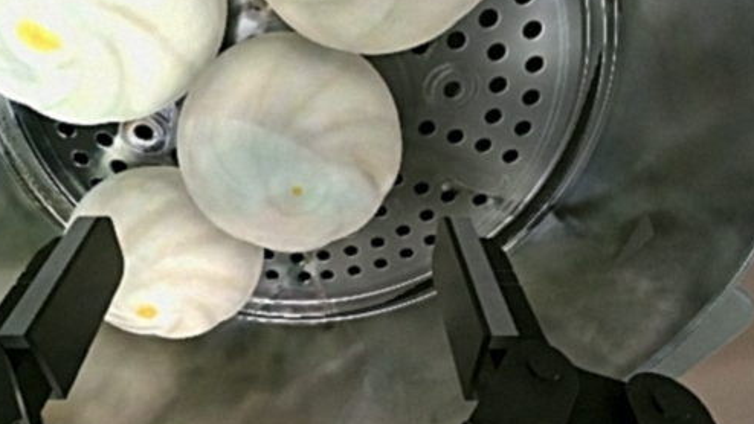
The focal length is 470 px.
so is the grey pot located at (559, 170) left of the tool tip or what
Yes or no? No.
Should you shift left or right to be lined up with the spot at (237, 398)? left
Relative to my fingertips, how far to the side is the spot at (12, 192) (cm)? left: 11.4
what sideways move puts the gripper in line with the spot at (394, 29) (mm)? right: 32
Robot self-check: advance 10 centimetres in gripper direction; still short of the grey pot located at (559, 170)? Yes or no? No.
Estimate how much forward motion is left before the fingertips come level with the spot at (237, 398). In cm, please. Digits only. 1.6
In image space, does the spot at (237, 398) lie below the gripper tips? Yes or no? Yes.
